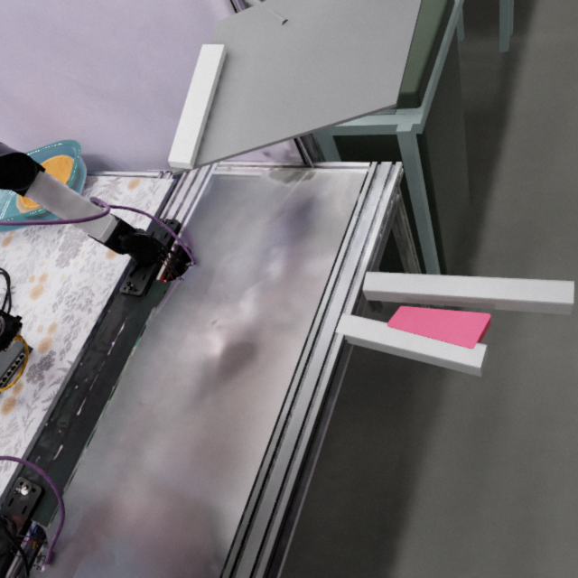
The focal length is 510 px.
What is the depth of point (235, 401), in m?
0.881
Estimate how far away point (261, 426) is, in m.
0.838
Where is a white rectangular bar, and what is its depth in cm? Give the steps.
Location: (189, 139)
Edges: (179, 167), (215, 44)
Span in pixels = √((215 - 179)² + (167 - 44)²) = 128 px
True span ≈ 18.7 cm
Distance = focal length · true span / span in pixels = 510 · 18.7 / 128 = 74.5 cm
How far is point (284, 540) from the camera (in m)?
0.803
